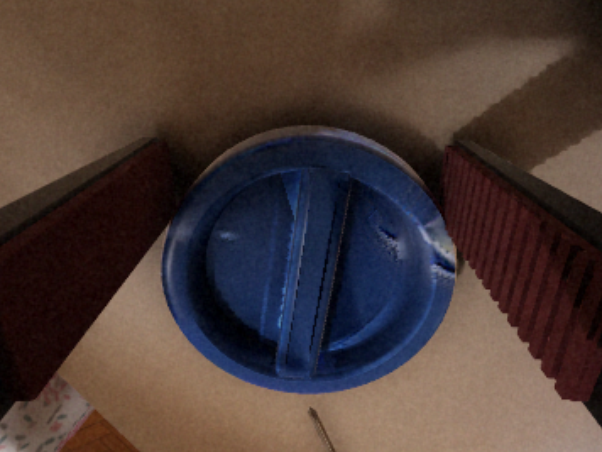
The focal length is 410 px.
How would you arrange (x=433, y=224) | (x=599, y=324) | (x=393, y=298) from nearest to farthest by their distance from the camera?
(x=599, y=324)
(x=433, y=224)
(x=393, y=298)

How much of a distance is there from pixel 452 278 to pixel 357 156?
0.046m

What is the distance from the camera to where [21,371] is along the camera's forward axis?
5.7 centimetres

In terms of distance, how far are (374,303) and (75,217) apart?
0.300 feet

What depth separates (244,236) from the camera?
0.123 metres

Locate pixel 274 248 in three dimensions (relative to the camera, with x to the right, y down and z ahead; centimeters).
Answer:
(-0.8, 0.7, 12.4)

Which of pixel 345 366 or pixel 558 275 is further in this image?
pixel 345 366

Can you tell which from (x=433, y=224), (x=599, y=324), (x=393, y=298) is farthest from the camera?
(x=393, y=298)

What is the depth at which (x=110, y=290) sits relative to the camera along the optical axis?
8.1cm

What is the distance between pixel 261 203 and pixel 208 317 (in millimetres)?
40

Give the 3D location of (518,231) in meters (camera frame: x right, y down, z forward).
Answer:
(0.039, 0.001, 0.071)

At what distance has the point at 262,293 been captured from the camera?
0.429ft

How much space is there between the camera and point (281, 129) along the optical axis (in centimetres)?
11.3

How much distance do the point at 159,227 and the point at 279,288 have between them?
42 mm

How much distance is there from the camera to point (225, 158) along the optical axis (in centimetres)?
10.6

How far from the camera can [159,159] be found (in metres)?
0.107

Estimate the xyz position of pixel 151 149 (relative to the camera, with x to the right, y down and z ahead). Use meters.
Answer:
(-0.038, -0.019, 0.104)

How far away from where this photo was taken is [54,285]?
64 mm

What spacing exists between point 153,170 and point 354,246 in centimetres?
6.0

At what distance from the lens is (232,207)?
0.391 ft

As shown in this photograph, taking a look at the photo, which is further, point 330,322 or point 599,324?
point 330,322

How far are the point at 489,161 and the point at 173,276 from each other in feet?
0.291

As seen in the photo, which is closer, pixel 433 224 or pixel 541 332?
pixel 541 332
